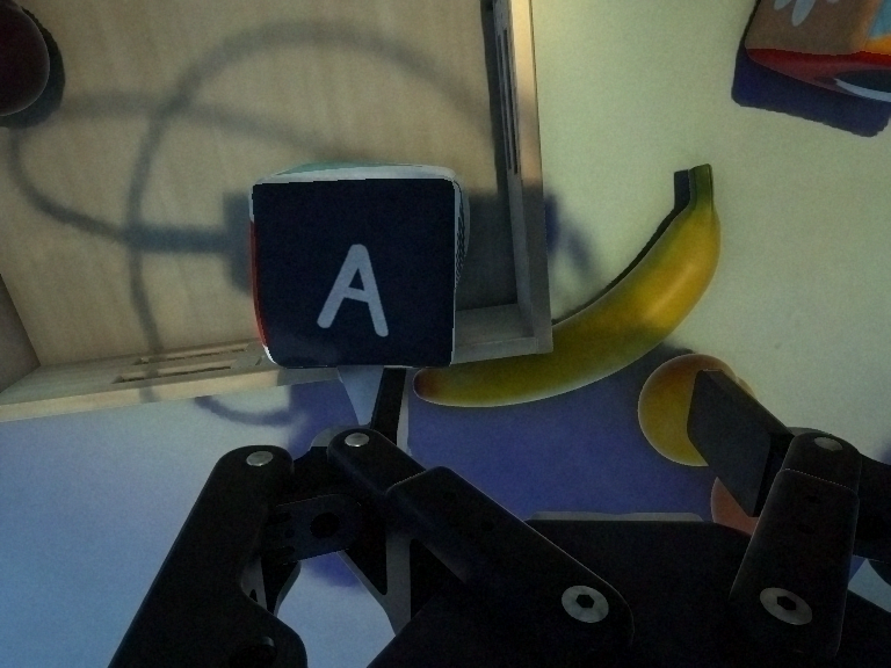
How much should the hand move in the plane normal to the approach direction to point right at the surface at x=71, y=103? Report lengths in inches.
You'd move 7.9 in left and 3.2 in up.
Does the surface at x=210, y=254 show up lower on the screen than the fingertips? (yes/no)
No.
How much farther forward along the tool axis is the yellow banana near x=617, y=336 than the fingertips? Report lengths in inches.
I'd say 4.0 in.
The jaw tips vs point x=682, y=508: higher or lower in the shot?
The jaw tips are higher in the shot.
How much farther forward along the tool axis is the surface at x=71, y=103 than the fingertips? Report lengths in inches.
I'd say 4.8 in.
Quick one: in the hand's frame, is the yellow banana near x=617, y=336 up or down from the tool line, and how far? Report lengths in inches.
Shift 0.9 in down.
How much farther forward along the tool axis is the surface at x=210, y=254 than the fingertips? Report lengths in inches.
I'd say 4.9 in.
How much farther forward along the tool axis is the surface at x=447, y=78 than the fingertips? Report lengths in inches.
I'd say 5.0 in.
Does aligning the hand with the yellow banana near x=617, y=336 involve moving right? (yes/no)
Yes
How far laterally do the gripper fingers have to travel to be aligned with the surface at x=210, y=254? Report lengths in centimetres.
14.9 cm left, roughly.
